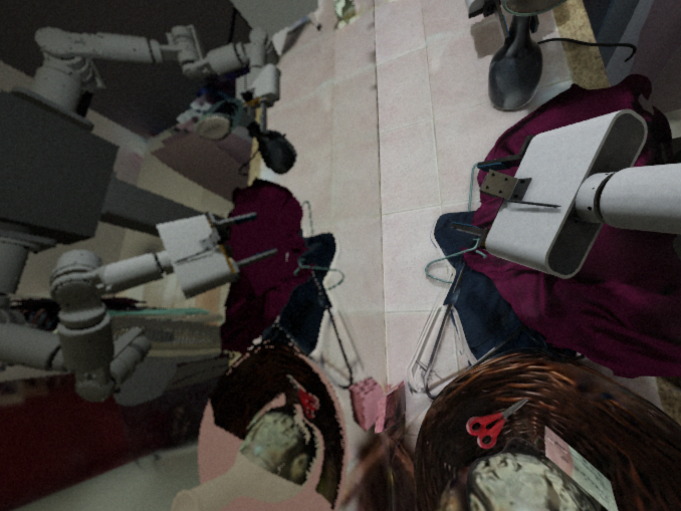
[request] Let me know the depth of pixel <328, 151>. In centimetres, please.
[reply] approx. 45.9 cm
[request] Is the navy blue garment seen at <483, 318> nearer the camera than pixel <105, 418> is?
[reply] no
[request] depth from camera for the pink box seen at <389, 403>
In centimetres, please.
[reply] approx. 49.2 cm
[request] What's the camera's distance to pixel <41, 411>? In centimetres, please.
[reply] approx. 13.8 cm
